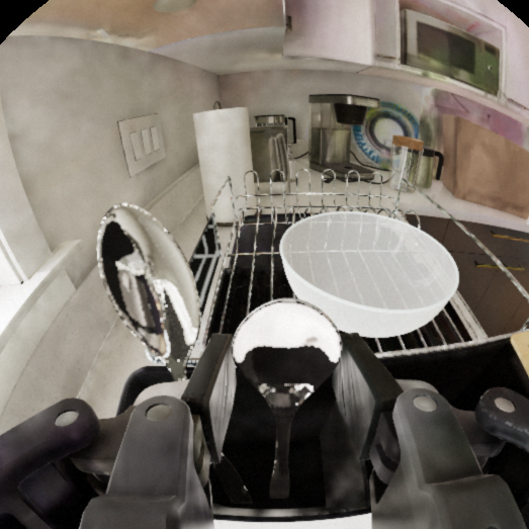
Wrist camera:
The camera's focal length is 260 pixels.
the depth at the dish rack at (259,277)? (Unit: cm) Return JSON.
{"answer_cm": 36}
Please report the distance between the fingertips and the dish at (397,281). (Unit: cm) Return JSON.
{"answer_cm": 24}
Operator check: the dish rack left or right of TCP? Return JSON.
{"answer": "left"}
